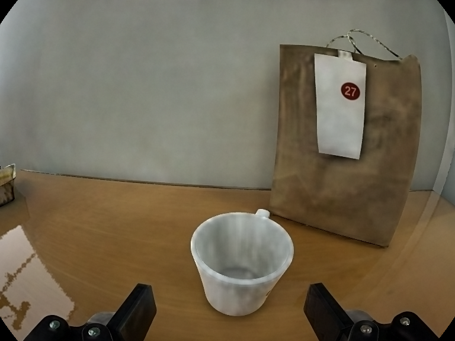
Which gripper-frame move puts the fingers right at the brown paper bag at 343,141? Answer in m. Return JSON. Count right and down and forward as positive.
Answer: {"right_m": 0.170, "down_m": -0.111, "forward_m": 0.143}
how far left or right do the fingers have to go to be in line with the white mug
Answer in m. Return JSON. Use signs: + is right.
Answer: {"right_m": 0.024}
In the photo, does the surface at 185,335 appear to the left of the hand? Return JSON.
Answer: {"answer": true}
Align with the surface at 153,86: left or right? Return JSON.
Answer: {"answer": "left"}
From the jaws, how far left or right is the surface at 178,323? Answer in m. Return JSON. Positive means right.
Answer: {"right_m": -0.055}
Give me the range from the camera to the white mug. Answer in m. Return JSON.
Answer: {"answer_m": 0.218}
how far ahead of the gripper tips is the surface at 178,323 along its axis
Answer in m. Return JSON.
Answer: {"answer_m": 0.051}
